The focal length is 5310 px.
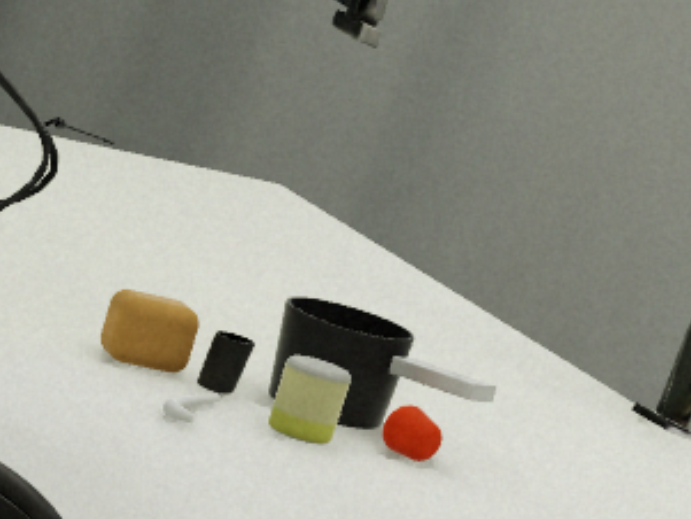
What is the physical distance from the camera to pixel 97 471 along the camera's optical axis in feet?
10.936

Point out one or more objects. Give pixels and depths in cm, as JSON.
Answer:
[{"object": "black beaker", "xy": [233, 347], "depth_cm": 369.1}, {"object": "toy loaf", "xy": [166, 347], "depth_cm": 370.7}, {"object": "green can", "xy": [292, 414], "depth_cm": 361.4}, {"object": "red block", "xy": [409, 435], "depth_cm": 364.9}]

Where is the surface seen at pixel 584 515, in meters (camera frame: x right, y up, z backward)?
(0.164, -0.176, -3.646)

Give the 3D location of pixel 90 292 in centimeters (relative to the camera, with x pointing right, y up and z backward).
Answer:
(-18.9, -2.5, -394.6)

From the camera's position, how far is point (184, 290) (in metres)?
4.071

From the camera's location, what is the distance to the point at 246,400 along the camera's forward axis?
3.705 m

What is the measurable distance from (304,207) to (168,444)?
1.191 m

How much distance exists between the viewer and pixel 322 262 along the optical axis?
4.389m

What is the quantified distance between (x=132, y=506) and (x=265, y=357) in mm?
637

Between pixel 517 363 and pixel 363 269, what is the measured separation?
10.94 inches

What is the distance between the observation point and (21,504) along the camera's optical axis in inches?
102.59

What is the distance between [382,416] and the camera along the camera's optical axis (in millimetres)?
3734

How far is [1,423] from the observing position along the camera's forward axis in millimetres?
3394

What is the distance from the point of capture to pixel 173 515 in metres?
3.271
